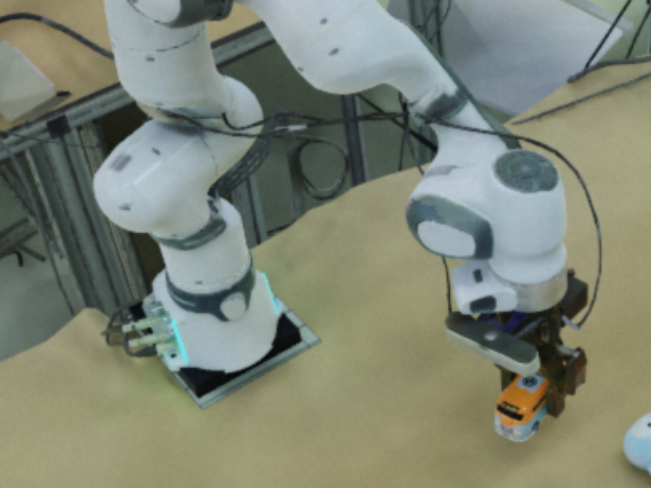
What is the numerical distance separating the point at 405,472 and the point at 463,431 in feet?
0.329

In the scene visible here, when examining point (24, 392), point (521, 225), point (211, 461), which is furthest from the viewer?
point (24, 392)

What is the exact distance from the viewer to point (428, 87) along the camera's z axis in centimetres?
144.4

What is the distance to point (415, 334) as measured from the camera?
6.013 feet

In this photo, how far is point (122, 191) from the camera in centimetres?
153.2

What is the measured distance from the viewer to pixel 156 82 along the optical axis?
4.867 feet

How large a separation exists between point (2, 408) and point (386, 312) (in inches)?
21.88

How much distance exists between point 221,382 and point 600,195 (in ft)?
2.212

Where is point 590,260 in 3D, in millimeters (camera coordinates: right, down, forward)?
(396, 25, 1902)

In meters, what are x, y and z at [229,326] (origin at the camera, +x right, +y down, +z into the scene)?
(-0.130, 0.112, 1.757)

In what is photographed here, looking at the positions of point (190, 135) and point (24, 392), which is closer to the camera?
point (190, 135)

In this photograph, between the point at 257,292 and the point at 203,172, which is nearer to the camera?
the point at 203,172

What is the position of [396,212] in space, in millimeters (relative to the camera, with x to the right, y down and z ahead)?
(112, -50, 2043)

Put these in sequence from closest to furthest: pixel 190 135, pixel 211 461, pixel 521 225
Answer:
pixel 521 225
pixel 190 135
pixel 211 461

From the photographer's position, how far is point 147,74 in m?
1.477

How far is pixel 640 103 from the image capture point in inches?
85.93

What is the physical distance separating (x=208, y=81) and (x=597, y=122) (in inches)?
34.24

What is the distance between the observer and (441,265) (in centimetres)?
193.6

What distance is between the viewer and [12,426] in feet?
5.907

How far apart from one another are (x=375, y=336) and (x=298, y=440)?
0.212 metres

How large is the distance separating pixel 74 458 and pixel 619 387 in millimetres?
736

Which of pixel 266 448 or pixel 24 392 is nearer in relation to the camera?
pixel 266 448

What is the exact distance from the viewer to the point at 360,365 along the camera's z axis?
70.92 inches
